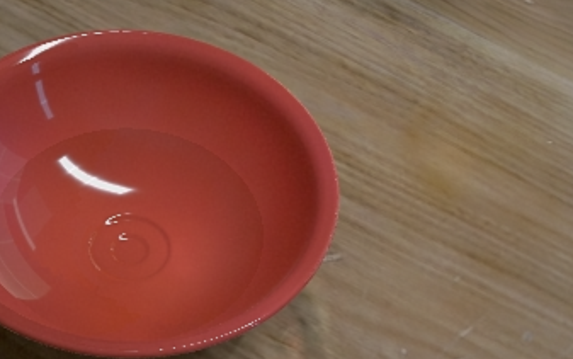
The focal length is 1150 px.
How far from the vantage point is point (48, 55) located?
1.602ft

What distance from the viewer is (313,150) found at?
47.3 centimetres

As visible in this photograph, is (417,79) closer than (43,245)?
No

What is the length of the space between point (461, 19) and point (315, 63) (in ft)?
0.303

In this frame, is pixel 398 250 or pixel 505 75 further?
pixel 505 75

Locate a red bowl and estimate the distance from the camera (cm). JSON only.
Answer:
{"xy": [140, 145], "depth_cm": 51.2}

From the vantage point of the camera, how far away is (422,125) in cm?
56.5

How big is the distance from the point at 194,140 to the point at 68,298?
0.094 meters

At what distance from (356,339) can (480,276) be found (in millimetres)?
69

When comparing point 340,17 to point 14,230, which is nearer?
point 14,230

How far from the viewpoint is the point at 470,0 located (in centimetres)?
63.1

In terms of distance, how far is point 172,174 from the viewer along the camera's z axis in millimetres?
509

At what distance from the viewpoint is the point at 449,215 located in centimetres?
53.0

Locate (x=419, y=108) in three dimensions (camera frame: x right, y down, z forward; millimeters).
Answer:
(66, -36, 572)

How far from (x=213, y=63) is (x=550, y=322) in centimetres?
18.5

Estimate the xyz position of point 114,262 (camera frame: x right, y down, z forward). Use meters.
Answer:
(-0.072, 0.035, 0.483)

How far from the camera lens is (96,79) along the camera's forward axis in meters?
0.503

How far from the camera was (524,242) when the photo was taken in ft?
1.724
